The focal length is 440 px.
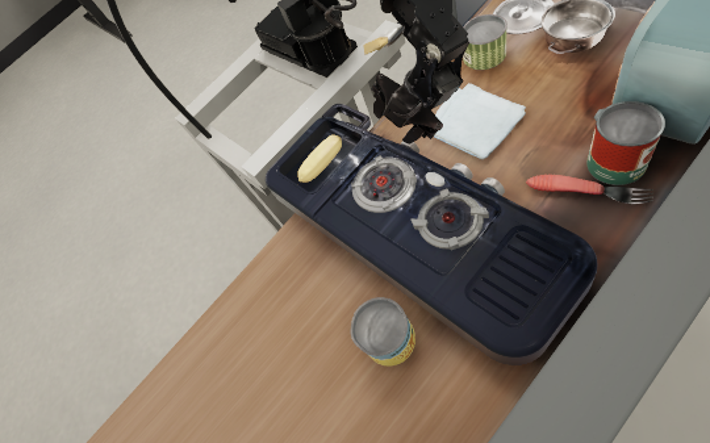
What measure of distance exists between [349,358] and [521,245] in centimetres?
23.8

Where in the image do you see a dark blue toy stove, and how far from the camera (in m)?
(396,189), 0.582 m

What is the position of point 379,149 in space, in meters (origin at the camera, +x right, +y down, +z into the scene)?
(0.034, -0.103, 0.630)

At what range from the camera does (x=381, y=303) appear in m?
0.513

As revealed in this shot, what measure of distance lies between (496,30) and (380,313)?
46.5cm

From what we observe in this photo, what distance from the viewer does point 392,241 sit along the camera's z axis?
552 mm

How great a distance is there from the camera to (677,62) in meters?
0.461

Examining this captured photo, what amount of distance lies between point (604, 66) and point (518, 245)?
32.7 centimetres

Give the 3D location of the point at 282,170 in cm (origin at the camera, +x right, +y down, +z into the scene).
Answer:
(-11.3, -8.0, 67.6)

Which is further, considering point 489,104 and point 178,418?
point 489,104

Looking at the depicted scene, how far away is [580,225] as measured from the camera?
1.773 ft

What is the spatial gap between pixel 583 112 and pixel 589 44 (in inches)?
4.62

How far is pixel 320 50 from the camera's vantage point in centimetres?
76.1

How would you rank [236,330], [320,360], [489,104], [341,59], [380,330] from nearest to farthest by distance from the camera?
[380,330] → [320,360] → [236,330] → [489,104] → [341,59]

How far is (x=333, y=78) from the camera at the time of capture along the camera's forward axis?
79.3 cm

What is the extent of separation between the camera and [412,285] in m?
0.513

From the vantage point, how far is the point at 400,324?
49.5 centimetres

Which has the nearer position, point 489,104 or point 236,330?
point 236,330

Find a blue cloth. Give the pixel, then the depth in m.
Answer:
(476, 133), 0.638 m
